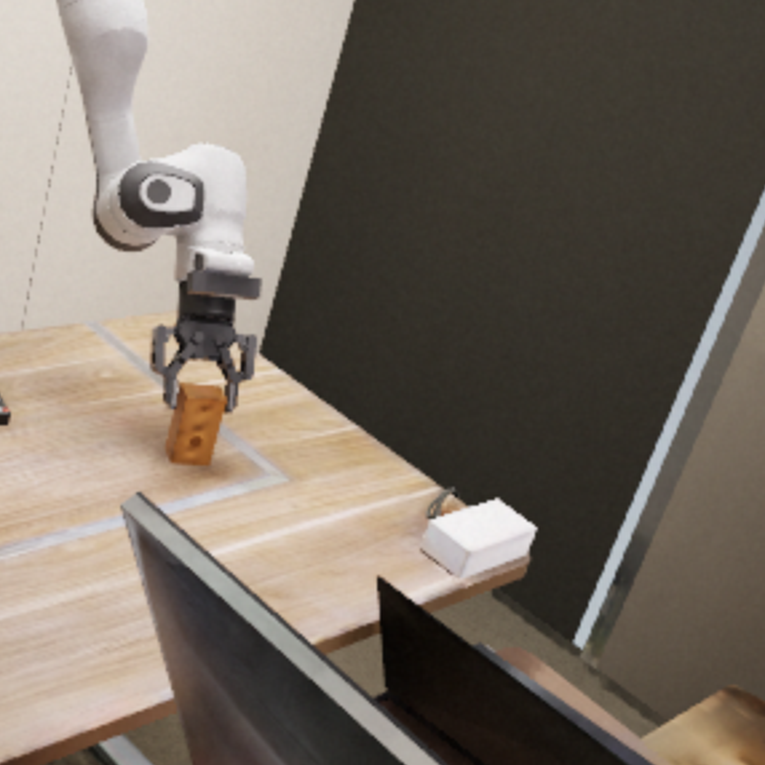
Find the depth of the orange brown block at (201, 423). I need it in m. Leave out the unit.
Answer:
1.71
how wide is the white box at (504, 533), more than 0.2 m? (Y/N)
Answer:
N
What distance separates the white box at (504, 533) from the camera, in m? Leave out the unit.
Answer:
1.67
